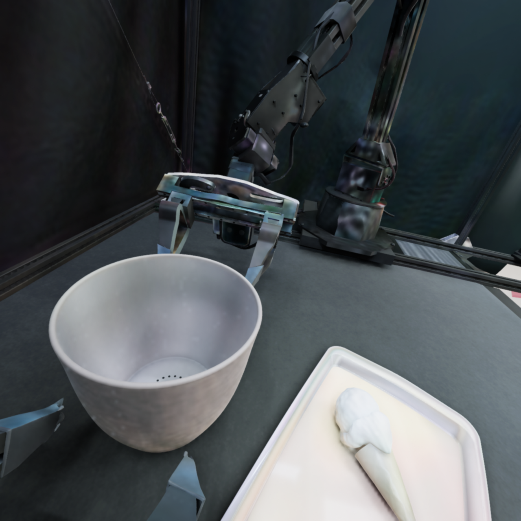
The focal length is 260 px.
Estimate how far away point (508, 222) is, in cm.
70.9
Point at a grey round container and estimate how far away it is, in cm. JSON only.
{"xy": [140, 319], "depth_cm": 23.1}
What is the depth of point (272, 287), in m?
0.397
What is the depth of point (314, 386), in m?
0.255
